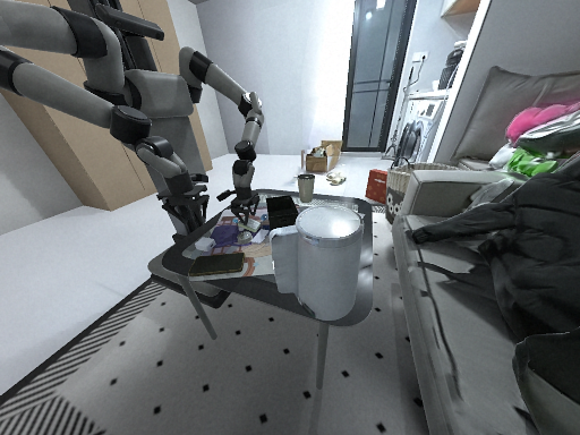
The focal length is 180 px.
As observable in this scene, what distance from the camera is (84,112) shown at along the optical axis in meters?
0.341

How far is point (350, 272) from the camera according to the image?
0.349 metres

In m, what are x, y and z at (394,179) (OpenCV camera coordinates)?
(0.763, -0.276, 1.309)

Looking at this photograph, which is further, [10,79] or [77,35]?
[77,35]

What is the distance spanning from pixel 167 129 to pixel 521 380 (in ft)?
3.560

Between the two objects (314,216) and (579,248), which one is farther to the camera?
(579,248)

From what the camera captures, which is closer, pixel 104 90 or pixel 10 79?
pixel 10 79

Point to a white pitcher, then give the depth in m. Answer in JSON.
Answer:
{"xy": [322, 274], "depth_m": 0.342}

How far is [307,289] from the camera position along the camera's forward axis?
0.382 metres

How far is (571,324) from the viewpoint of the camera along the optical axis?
1.096 feet

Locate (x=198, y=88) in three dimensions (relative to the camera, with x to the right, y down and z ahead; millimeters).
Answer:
(-382, -539, 753)

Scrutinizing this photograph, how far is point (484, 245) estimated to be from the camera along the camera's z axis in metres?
0.610

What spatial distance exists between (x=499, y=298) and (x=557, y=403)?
0.285 meters

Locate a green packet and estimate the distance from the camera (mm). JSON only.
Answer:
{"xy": [521, 162], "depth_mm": 811}

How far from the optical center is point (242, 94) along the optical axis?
735 millimetres

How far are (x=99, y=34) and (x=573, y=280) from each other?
1203 mm

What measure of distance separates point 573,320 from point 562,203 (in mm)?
443

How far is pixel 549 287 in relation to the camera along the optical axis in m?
0.374

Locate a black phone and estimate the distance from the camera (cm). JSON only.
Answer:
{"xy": [222, 267], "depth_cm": 54.5}

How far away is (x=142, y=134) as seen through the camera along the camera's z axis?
15.20 inches

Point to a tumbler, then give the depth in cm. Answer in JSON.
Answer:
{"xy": [306, 187], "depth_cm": 85.0}
